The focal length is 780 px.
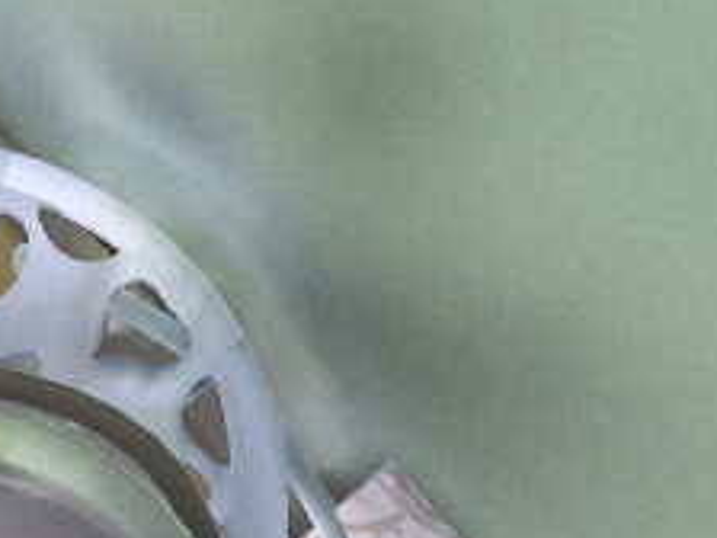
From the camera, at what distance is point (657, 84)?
19.3cm

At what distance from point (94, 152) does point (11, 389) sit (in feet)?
0.976

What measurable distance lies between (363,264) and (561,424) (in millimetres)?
90

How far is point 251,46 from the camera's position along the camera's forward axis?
0.273 metres

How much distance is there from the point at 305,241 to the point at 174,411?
4.54 inches

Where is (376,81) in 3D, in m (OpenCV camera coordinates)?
(0.002, -0.054, 0.245)

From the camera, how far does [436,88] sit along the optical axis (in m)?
0.232

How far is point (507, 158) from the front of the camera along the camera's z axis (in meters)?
0.230

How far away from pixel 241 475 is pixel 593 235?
116 millimetres

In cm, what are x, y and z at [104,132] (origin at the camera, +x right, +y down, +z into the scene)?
(-12.7, -6.5, 37.6)

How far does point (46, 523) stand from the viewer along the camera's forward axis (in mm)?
128

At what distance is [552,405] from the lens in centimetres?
27.1

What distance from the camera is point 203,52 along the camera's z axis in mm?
292

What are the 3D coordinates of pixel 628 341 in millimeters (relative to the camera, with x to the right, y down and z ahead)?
(74, 22, 236)

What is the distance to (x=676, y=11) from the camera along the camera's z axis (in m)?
0.183

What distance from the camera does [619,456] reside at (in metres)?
0.264
